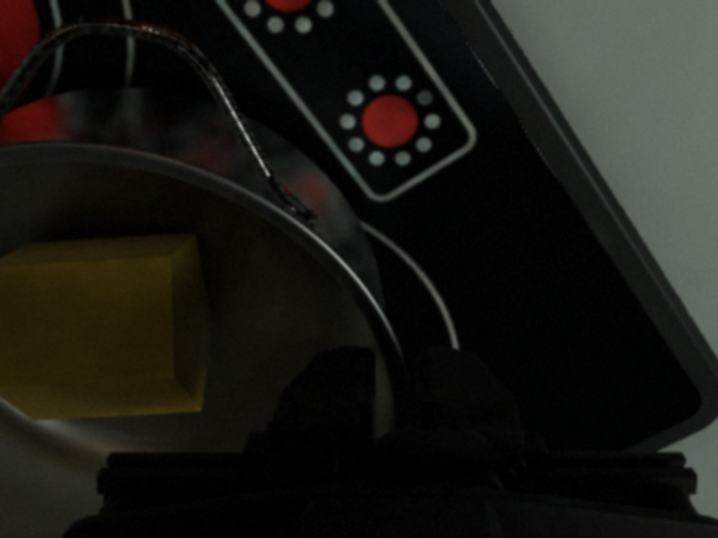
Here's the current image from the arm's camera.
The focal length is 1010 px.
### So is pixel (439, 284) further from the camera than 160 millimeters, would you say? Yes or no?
yes

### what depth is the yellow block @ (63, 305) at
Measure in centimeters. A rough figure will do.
21 centimeters

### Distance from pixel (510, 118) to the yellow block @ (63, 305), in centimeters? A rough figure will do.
10 centimeters

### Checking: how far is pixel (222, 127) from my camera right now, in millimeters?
198 millimeters

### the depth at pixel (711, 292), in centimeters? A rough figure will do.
25 centimeters

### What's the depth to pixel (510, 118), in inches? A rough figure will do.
9 inches

